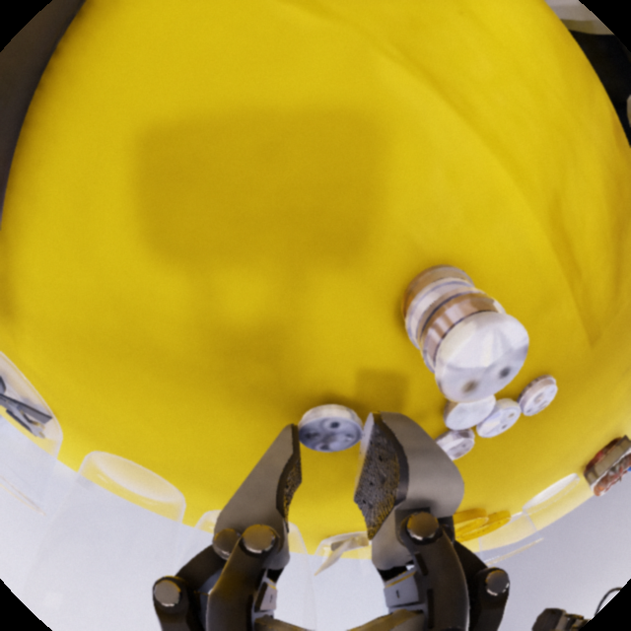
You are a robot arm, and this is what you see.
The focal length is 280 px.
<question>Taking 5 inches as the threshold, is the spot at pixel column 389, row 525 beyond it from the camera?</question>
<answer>no</answer>
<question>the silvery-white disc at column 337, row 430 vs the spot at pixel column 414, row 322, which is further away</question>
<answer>the silvery-white disc at column 337, row 430</answer>
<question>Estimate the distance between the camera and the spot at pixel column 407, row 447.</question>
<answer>2.6 inches</answer>
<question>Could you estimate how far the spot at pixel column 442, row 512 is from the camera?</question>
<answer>2.4 inches</answer>
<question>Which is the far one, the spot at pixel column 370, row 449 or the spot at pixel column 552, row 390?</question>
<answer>the spot at pixel column 552, row 390</answer>
